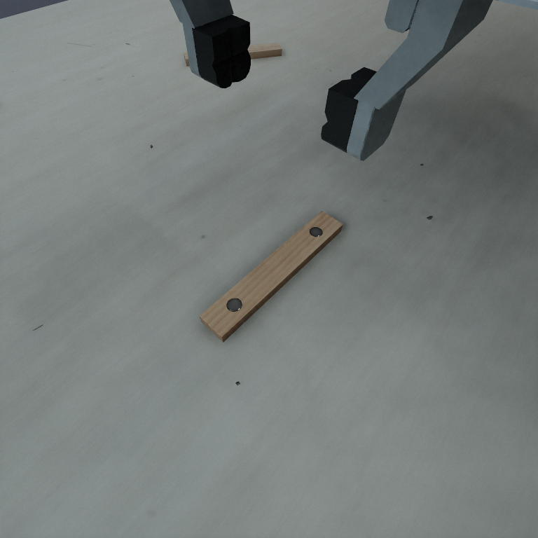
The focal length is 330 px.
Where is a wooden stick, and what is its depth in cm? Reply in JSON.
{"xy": [235, 312], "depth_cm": 17.4}
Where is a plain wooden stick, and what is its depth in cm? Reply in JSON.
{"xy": [260, 50], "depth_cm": 35.9}
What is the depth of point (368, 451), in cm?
14.4
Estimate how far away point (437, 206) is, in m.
0.233
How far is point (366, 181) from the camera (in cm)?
24.7
